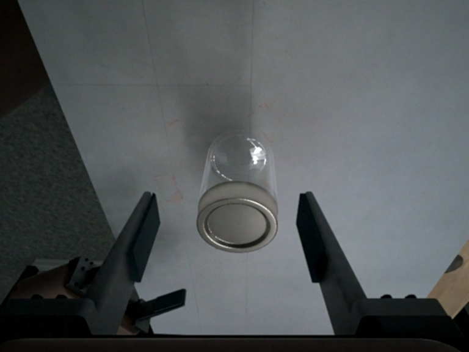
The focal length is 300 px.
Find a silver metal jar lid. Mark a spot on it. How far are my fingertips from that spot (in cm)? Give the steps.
Where the fingertips would meet: pixel (228, 208), depth ≈ 16.7 cm
Silver metal jar lid: pixel (231, 223), depth ≈ 26.0 cm
Forward = object depth − fingertip depth = 26.0 − 16.7 = 9.3 cm
Right of the fingertips ≈ 0.1 cm
Down from the fingertips ≈ 2.4 cm
Total distance = √(forward² + right² + down²) = √(9.3² + 0.1² + 2.4²) = 9.6 cm
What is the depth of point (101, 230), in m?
1.360
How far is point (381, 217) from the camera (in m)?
0.390
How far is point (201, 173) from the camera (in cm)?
35.9
